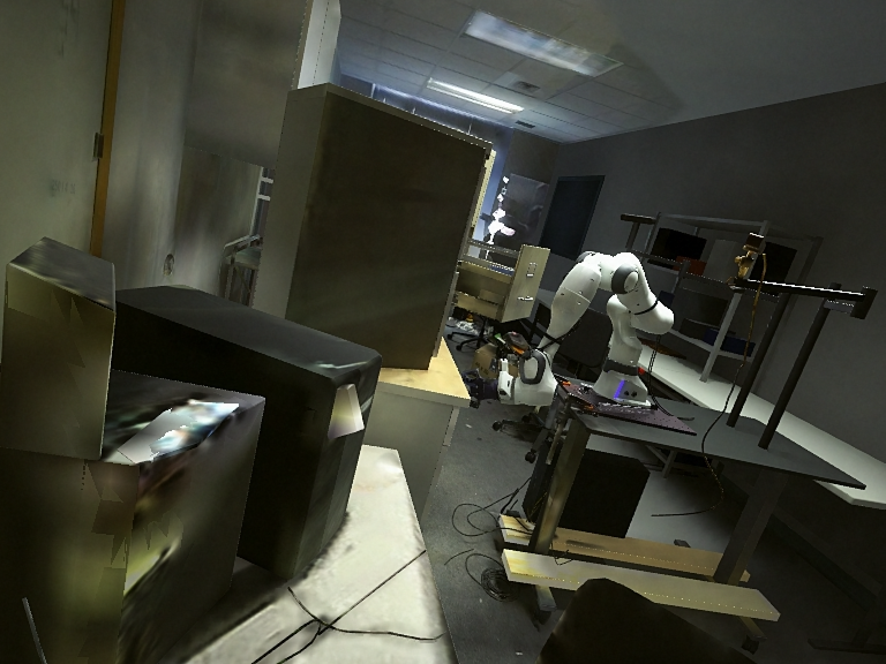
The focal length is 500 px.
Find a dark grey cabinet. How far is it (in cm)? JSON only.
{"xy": [342, 149], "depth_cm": 119.3}
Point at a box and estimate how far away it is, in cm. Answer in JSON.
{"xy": [53, 278], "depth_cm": 45.2}
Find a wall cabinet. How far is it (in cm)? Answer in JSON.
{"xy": [305, 58], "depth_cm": 160.4}
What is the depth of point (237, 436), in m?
0.67
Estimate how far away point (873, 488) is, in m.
2.10
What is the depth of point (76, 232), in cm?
104.3
